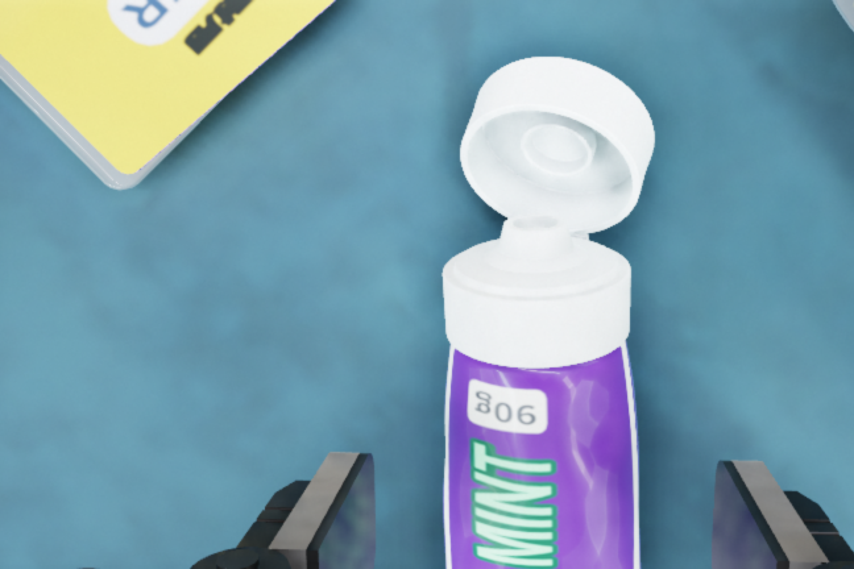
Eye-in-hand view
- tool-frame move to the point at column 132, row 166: 7.9 centimetres to the left, 5.6 centimetres up, 3.0 centimetres forward
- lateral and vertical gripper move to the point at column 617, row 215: 1.3 centimetres to the right, 4.8 centimetres up
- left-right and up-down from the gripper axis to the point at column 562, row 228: 0.3 centimetres to the right, 4.7 centimetres up
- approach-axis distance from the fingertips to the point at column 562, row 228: 0.9 centimetres
